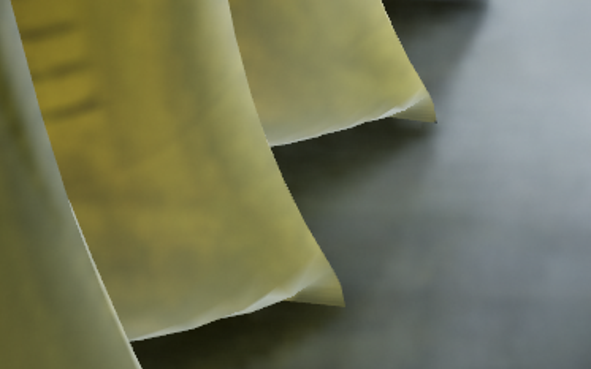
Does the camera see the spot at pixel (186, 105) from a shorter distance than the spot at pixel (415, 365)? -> Yes.
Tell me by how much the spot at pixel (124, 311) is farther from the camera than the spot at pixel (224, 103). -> ~4.1 cm.
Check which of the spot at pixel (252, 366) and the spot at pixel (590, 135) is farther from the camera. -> The spot at pixel (590, 135).
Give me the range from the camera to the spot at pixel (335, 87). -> ~29.8 cm.
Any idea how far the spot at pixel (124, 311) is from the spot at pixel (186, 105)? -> ~5.9 cm.
